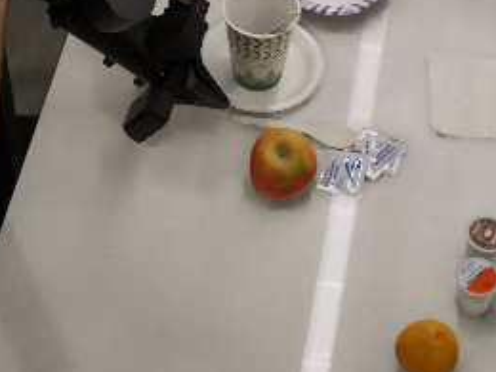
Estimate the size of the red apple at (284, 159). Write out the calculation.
True size ≈ 7.7 cm
Endpoints: (284, 127), (284, 198)
Apparent size = 198 - 127 = 71 px
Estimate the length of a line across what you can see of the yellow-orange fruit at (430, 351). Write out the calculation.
True size ≈ 6.5 cm
Endpoints: (395, 351), (459, 351)
Apparent size = 459 - 395 = 64 px
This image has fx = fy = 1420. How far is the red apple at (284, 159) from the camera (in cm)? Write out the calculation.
Depth = focal length × true size / apparent size = 1420 × 7.7 / 71 = 154.0 cm
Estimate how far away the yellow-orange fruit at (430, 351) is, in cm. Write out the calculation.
Depth = focal length × true size / apparent size = 1420 × 6.5 / 64 = 144.2 cm
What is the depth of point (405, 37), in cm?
174.9
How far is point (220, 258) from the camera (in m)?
1.529
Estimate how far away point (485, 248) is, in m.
1.510
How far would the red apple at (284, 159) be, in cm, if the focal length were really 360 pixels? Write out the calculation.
Depth = focal length × true size / apparent size = 360 × 7.7 / 71 = 39.0 cm
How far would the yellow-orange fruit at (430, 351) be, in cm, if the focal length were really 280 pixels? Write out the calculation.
Depth = focal length × true size / apparent size = 280 × 6.5 / 64 = 28.4 cm
